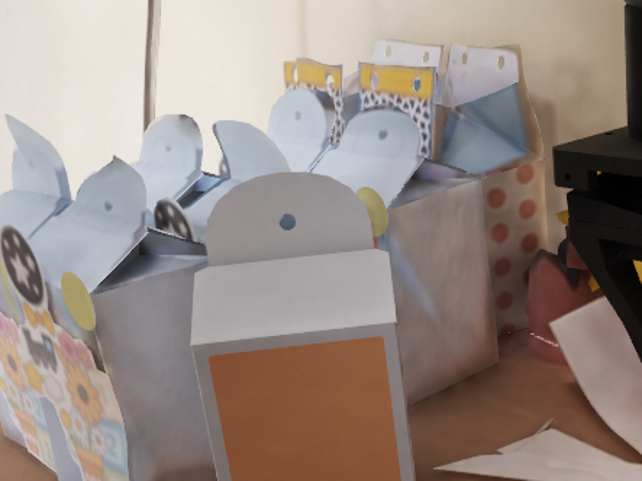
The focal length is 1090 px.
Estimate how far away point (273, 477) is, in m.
0.345
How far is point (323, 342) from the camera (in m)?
0.331
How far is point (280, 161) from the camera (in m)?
0.436
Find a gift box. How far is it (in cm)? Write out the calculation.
Location: (332, 323)
Edge pixels: (200, 393), (402, 369)
Apparent size = √((402 - 200)² + (393 - 369)²) = 203 px
Actual size ≈ 6.2 cm
Distance = focal length · actual size / apparent size = 1090 · 6.2 / 203 = 33.3 cm
